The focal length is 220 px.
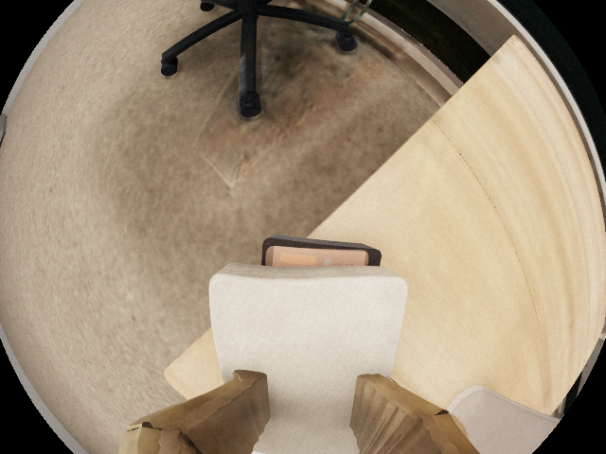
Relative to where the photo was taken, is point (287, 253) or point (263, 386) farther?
point (287, 253)

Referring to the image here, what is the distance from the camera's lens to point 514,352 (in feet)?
0.439

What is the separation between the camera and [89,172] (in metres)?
0.581

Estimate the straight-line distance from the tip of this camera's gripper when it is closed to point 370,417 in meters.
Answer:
0.037

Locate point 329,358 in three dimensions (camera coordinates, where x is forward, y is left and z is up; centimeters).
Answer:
(7.2, -1.0, -4.9)

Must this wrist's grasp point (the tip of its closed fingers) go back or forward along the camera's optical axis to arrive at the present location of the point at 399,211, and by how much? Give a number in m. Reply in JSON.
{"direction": "forward", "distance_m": 0.043}

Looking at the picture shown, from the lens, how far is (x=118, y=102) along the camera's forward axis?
1.879 feet

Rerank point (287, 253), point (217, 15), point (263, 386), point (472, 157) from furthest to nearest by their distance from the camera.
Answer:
1. point (217, 15)
2. point (472, 157)
3. point (287, 253)
4. point (263, 386)

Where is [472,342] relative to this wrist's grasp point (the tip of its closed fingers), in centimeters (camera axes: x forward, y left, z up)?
(4.6, -14.4, -2.6)

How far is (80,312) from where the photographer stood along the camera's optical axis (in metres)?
0.599

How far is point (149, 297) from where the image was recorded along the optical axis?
0.592 metres

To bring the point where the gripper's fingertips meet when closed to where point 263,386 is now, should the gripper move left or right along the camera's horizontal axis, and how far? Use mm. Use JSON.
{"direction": "left", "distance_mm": 17}

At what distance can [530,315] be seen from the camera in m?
0.133

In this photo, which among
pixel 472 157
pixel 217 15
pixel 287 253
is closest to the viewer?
pixel 287 253

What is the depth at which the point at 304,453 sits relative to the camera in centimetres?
7.5

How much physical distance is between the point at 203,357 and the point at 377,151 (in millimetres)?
609

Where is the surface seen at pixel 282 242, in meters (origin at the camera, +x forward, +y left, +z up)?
(0.104, 0.010, -0.007)

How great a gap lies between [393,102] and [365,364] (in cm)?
71.0

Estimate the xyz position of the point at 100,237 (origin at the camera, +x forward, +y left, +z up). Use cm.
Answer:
(58.7, 75.6, -4.1)

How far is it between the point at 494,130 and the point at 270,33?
79.0 cm

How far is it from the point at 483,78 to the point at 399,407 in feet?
0.832

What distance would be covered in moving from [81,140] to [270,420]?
1.184m

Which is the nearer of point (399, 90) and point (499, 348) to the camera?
point (499, 348)

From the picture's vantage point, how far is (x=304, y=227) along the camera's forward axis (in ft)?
1.913

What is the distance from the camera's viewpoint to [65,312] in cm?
60.1

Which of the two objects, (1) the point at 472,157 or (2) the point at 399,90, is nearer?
(1) the point at 472,157

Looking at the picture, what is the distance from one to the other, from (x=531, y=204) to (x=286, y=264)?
0.229 metres
